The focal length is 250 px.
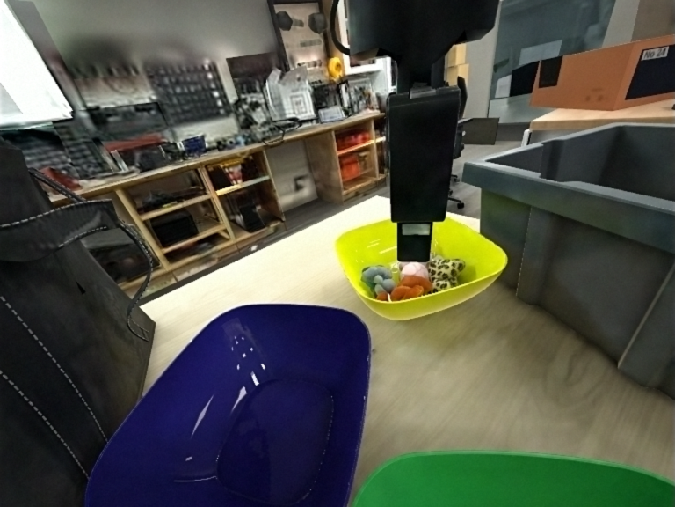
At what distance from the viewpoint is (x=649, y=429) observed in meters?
0.210

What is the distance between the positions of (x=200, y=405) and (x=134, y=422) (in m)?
0.057

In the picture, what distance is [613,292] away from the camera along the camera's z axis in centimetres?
24.1

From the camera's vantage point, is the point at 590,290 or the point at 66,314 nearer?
the point at 66,314

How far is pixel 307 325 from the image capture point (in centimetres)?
29.4

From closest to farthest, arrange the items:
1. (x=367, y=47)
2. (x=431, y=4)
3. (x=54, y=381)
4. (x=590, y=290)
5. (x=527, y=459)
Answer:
(x=431, y=4) < (x=367, y=47) < (x=527, y=459) < (x=54, y=381) < (x=590, y=290)

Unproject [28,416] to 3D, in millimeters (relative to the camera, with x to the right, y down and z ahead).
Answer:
(-192, 101, 156)

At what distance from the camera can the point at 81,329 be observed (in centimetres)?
20.6

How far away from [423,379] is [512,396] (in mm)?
84

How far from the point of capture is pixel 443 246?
0.415 metres

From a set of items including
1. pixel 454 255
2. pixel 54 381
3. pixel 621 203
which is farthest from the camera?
pixel 454 255

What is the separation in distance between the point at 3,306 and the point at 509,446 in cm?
37.5

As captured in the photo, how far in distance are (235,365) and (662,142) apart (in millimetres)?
627

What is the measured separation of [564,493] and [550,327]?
0.670 ft

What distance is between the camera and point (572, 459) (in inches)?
5.57

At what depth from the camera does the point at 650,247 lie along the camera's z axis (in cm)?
20.4

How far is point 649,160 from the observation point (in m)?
0.353

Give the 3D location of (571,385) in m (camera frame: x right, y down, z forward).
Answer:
(0.231, 0.130, 0.248)

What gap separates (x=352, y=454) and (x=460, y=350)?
17.9cm

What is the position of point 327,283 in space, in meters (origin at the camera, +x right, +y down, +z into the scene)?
(-0.018, 0.054, 0.448)

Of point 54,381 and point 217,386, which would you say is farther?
point 217,386

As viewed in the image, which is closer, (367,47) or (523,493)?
(367,47)

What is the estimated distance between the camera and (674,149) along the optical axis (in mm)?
330
